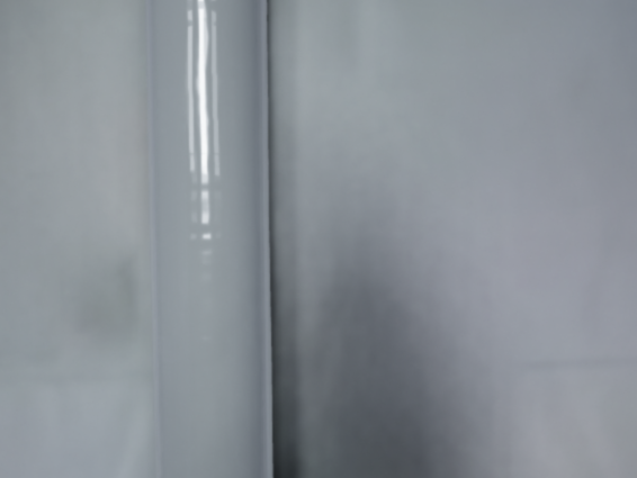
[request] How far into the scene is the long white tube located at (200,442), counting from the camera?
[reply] The depth is 326 mm.
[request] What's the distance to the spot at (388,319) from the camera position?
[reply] The depth is 369 mm.
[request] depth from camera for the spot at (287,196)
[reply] It's 365 mm away.
